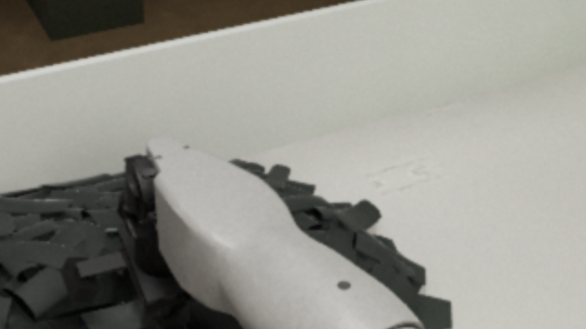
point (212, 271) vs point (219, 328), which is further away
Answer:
point (219, 328)
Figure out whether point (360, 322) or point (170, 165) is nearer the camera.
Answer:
point (360, 322)
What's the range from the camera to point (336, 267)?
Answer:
28.1 inches
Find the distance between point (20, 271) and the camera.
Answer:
43.0 inches
